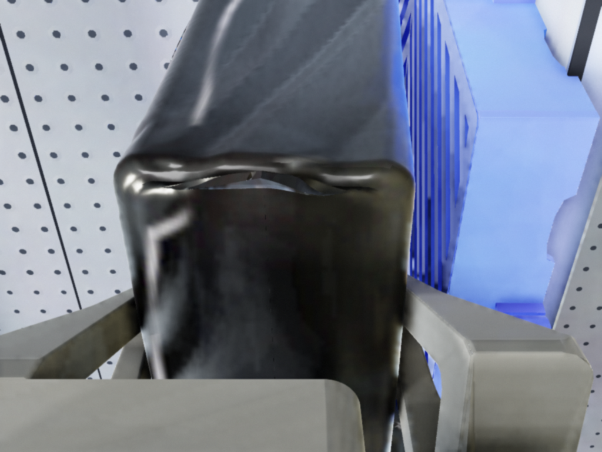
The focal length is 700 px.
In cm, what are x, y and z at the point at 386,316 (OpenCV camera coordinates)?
(1.8, 1.9, 15.1)

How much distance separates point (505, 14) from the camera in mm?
220

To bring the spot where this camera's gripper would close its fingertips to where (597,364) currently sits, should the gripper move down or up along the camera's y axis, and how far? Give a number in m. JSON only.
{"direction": "down", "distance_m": 0.121}

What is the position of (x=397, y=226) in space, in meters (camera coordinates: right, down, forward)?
(0.019, 0.000, 0.139)

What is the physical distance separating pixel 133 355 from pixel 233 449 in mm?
85

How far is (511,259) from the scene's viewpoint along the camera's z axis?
0.208 m

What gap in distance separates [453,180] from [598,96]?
0.149 ft

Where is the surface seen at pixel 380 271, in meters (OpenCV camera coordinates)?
(0.016, 0.009, 0.144)

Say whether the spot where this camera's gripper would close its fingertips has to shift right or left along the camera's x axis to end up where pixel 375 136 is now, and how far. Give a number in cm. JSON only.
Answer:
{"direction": "right", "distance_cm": 2.3}

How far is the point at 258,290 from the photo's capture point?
0.146 metres

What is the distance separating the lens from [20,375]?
0.110 m

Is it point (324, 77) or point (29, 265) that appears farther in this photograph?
point (29, 265)

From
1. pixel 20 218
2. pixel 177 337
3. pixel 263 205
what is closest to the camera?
pixel 263 205

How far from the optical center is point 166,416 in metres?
0.105

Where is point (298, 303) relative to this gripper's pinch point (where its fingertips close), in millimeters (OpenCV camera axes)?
(7, -3, -44)

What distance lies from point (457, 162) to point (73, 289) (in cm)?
51.7

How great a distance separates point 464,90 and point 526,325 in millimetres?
89

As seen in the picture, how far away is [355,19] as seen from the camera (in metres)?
0.210

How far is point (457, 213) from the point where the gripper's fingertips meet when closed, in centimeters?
5.9

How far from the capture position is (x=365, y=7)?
0.219 meters

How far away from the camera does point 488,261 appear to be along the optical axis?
0.209m

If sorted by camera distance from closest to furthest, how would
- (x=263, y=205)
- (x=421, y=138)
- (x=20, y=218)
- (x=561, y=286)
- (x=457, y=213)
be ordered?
(x=263, y=205) → (x=457, y=213) → (x=561, y=286) → (x=421, y=138) → (x=20, y=218)

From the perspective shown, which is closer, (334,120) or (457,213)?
(334,120)

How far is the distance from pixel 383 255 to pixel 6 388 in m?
0.073

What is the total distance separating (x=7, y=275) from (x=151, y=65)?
260 mm

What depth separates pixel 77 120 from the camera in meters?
0.537

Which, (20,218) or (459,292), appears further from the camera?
(20,218)
